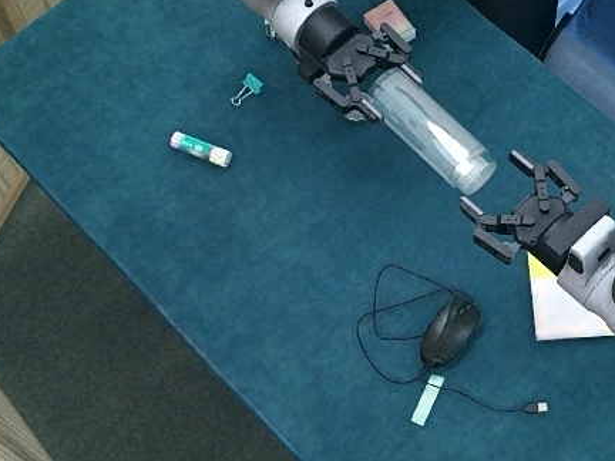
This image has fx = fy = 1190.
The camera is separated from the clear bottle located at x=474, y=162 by 1.52 meters.
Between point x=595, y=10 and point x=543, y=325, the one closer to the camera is point x=543, y=325.
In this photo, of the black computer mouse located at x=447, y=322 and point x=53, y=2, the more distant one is point x=53, y=2.
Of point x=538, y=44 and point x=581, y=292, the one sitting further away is point x=538, y=44.
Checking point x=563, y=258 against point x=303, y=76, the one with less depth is point x=563, y=258.
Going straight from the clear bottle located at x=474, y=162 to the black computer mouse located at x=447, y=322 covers 0.26 meters.
